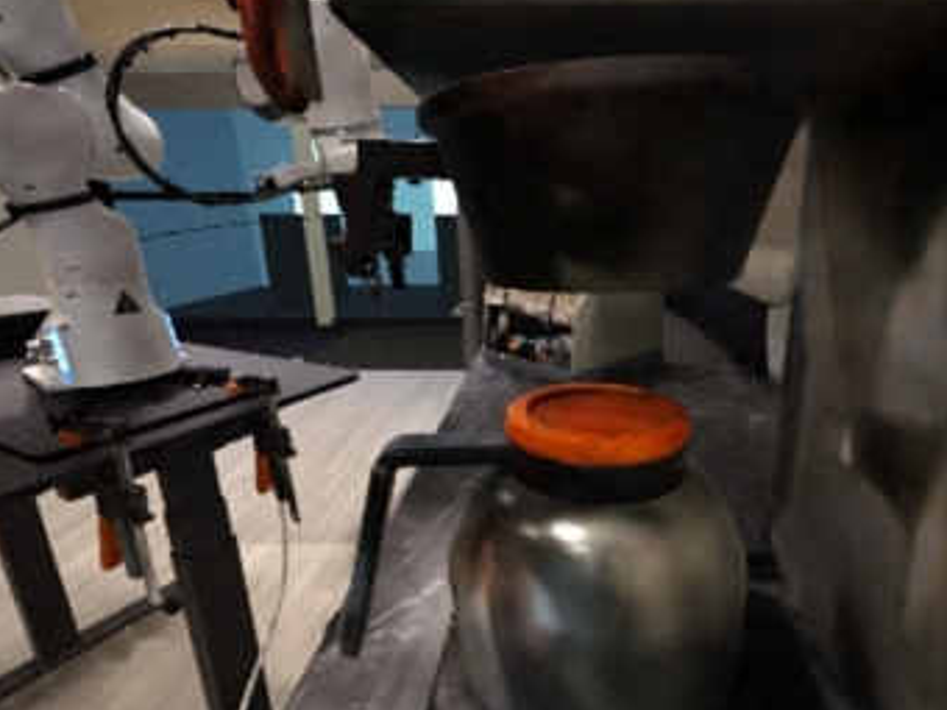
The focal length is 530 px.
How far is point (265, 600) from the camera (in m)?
1.64
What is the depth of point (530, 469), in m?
0.26
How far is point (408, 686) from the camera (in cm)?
33.8
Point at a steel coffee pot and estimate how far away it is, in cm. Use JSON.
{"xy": [569, 622], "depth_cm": 23.6}
